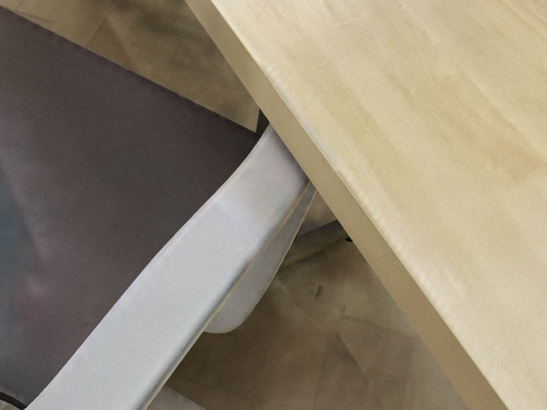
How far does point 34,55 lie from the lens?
0.653 m

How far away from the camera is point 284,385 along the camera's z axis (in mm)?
950

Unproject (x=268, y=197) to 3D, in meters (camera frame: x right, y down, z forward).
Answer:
(-0.003, -0.004, 0.359)

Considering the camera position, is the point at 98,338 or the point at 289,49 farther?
the point at 289,49

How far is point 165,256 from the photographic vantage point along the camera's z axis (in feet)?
1.029

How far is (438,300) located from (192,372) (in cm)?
71.2

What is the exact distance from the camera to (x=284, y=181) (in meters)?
0.372

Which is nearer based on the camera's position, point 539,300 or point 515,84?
point 539,300

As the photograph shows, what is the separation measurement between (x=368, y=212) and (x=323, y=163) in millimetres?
40

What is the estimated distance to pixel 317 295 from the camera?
1043mm

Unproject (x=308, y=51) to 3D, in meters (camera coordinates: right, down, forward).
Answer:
(0.022, -0.096, 0.380)

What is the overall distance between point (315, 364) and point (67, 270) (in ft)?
1.812

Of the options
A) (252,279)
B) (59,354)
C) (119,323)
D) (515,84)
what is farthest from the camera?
(252,279)

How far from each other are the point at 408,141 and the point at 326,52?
8.1 cm

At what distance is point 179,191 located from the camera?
58.2 centimetres

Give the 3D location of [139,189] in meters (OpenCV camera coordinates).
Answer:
(-0.127, -0.014, 0.577)

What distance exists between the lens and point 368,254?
332 millimetres

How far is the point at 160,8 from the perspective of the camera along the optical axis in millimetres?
1385

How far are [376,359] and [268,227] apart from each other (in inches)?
28.10

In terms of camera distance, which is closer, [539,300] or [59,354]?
[539,300]

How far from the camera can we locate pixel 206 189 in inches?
23.11

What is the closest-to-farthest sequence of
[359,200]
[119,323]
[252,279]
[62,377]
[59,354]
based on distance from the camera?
[62,377]
[119,323]
[359,200]
[59,354]
[252,279]

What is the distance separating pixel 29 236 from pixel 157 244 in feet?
0.365
